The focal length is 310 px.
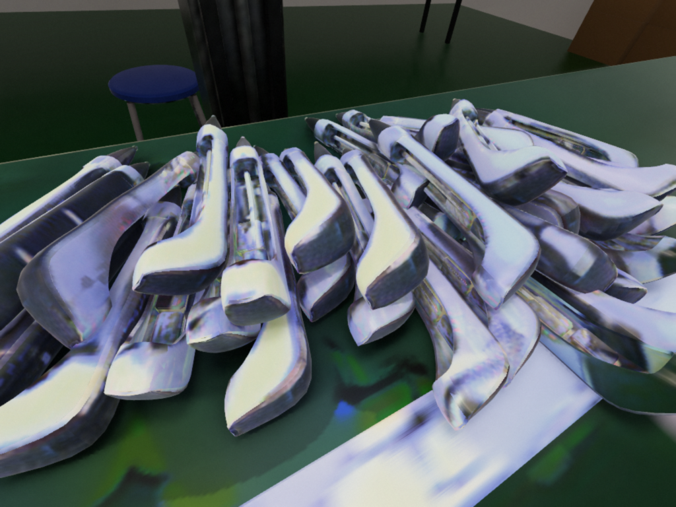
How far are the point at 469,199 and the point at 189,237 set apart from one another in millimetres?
153

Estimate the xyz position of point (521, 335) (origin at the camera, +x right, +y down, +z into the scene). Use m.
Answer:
(0.089, 0.040, 0.152)

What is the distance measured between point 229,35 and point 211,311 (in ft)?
1.151

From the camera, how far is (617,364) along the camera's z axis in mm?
161

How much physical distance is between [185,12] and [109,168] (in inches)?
9.56

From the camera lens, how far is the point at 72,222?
0.561 ft

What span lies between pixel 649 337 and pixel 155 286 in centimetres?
24.0

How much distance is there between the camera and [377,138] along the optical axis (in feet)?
0.799

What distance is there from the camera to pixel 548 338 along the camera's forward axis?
17.0 cm

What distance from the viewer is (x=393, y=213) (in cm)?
16.5

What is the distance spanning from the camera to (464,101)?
0.275 meters

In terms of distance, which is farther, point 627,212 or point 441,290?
point 627,212

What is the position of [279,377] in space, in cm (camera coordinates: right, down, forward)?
(-2.4, 5.2, 12.9)

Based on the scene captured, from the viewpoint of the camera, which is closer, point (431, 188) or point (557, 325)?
point (557, 325)

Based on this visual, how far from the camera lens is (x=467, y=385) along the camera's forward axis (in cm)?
13.1

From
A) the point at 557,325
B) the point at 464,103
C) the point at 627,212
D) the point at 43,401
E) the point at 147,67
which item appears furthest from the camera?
the point at 147,67

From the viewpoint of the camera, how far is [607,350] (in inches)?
6.32
